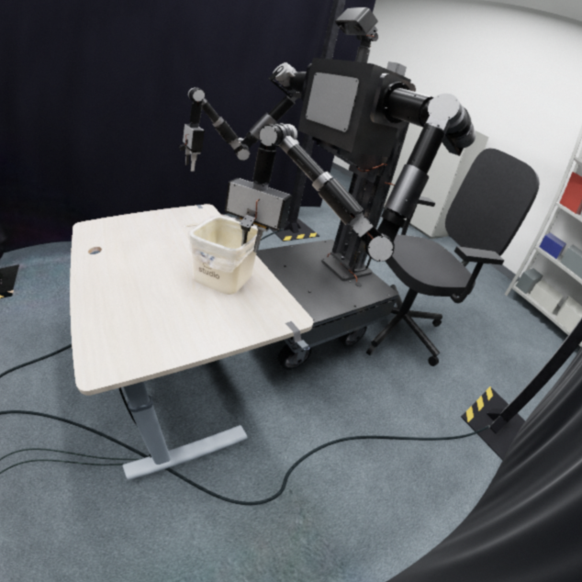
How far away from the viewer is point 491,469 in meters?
1.066

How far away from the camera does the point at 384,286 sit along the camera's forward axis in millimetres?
1384

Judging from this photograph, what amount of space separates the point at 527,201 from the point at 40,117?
250.4 centimetres

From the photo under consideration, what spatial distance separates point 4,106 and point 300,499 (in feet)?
7.618

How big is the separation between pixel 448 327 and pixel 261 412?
4.382 feet

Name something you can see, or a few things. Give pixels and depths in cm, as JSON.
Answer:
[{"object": "cream coloured square bin", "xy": [232, 285], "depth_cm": 83.6}]

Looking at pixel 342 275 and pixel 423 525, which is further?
pixel 342 275

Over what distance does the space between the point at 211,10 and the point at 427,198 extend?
1.707m

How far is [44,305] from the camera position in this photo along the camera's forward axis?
137.1 centimetres

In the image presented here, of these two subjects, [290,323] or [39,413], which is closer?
[290,323]

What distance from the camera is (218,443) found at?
1.014 m

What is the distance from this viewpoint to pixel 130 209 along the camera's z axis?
6.014ft

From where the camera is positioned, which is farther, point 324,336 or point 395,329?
point 395,329

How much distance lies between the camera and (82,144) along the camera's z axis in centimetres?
136.3

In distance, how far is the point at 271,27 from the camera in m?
1.553

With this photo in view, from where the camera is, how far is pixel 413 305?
1.987 metres

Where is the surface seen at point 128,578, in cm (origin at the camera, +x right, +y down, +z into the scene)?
(-49.5, 86.6, 58.1)

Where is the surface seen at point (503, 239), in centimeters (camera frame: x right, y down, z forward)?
(99.4, -24.1, 123.9)
